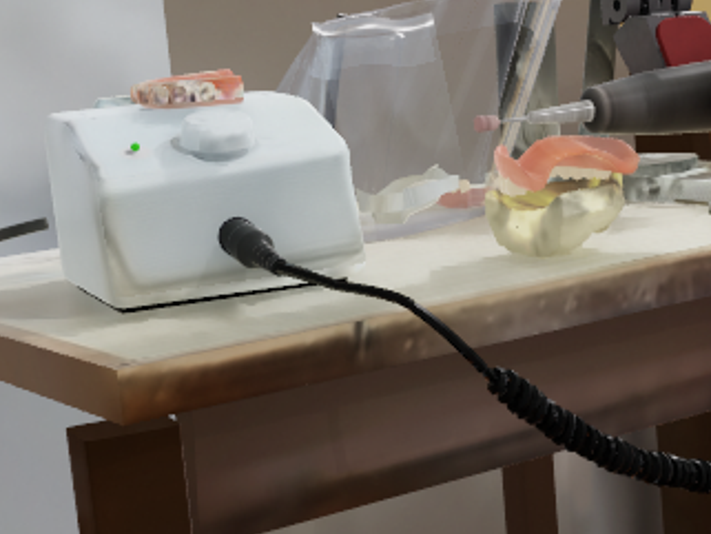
Measured in 3D, the distance from the pink denture at pixel (204, 89) to the surface at (122, 220) is 8.2 centimetres.
Straight-line distance, the cream plaster dental cast at pixel (576, 209) to the grey rotary handpiece at pixel (652, 114): 5.2 centimetres.
The distance from the camera to the pink denture at pixel (204, 89) is 72.1 centimetres.
